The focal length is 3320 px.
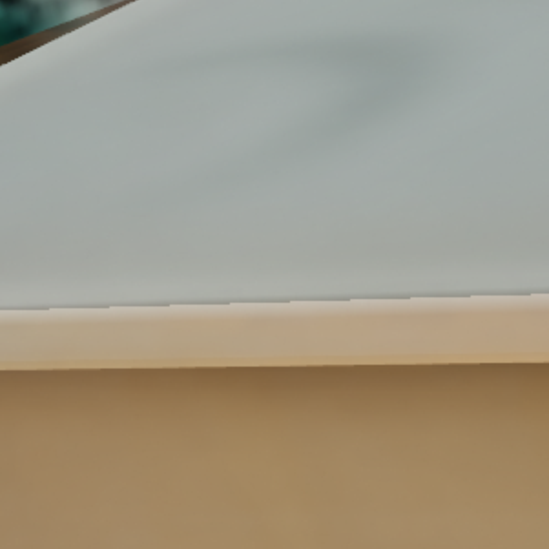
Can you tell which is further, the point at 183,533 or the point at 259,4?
the point at 259,4

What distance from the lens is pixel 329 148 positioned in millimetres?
385

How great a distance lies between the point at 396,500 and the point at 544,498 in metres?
0.02

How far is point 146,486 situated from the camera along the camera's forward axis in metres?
0.36

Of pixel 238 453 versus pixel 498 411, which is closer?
pixel 498 411

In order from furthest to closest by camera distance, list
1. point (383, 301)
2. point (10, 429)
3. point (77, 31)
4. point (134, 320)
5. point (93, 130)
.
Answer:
point (77, 31) > point (93, 130) > point (10, 429) > point (134, 320) > point (383, 301)

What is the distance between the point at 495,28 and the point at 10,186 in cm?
6.6

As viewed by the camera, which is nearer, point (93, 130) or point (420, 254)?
point (420, 254)

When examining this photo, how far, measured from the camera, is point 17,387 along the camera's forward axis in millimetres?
362

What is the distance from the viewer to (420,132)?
1.251 feet

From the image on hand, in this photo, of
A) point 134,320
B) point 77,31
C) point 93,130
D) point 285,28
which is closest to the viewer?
point 134,320

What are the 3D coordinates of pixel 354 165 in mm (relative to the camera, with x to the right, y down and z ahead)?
(9, -12, 374)

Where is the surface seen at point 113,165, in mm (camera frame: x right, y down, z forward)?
(-20, -13, 406)

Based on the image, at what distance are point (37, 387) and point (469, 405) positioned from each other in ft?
0.19

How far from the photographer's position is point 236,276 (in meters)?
0.34

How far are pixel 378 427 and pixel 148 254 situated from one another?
0.133 ft

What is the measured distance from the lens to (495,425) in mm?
323

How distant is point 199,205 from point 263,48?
7.9 cm

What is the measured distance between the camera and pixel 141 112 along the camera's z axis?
43.1 centimetres

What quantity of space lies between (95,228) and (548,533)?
0.252 ft

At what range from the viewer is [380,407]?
0.33 meters

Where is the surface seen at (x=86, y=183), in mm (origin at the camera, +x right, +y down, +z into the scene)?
(-23, -11, 400)

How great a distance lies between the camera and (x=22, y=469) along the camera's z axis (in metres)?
0.37
